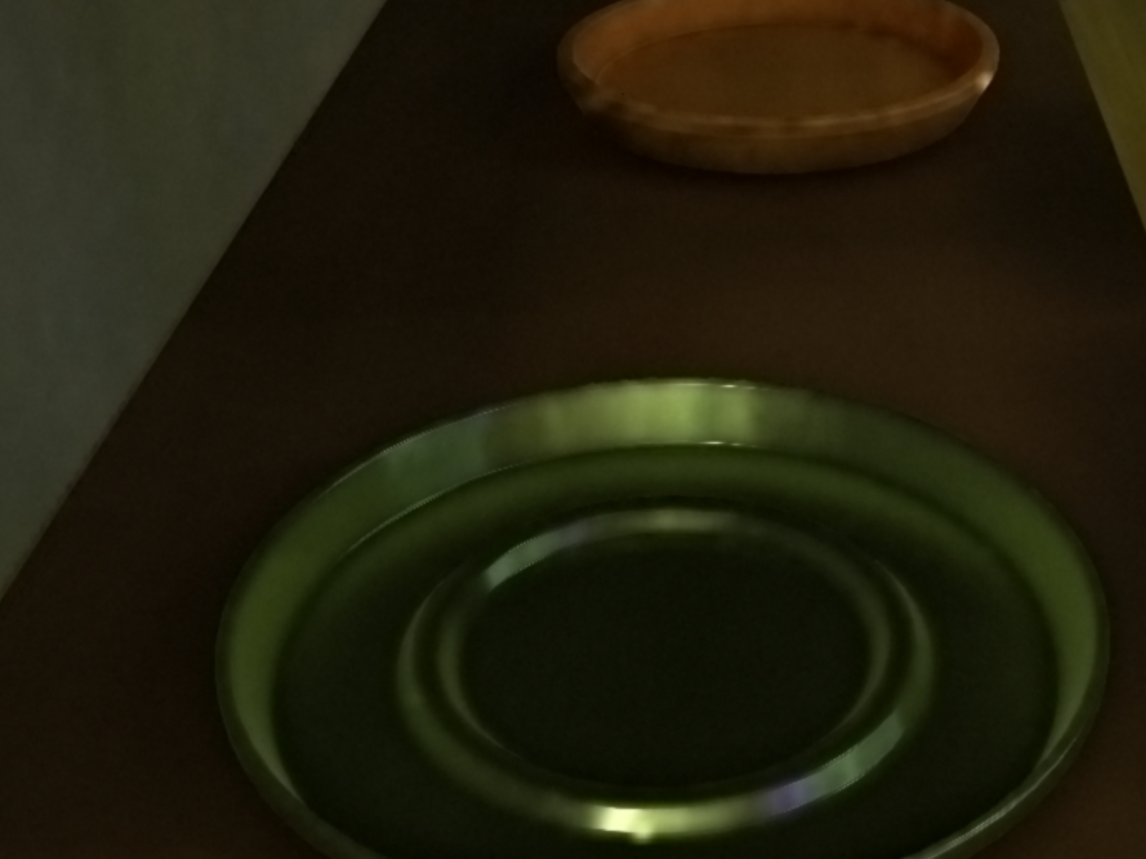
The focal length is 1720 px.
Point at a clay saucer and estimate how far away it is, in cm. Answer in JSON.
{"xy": [766, 44], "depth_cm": 75.2}
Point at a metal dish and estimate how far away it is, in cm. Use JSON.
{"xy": [446, 716], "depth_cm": 38.5}
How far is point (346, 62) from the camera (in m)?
0.785
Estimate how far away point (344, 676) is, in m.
0.406
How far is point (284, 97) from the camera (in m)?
0.692
